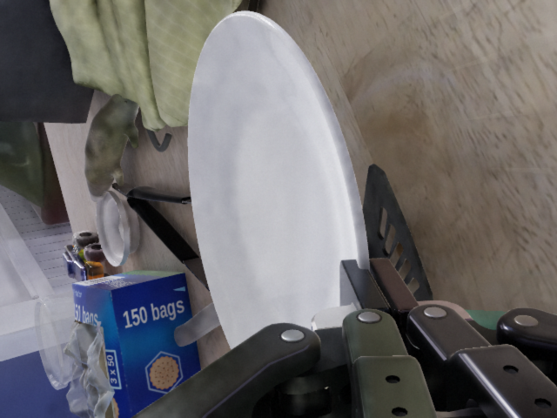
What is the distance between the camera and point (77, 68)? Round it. 54 centimetres.
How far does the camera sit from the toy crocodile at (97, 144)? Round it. I'd say 57 centimetres.
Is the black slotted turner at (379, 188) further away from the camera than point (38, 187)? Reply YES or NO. NO
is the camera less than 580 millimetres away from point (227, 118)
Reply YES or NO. YES
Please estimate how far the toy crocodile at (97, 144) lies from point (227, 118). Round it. Best guess: 34 centimetres.
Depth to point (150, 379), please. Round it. Somewhere near 51 centimetres.
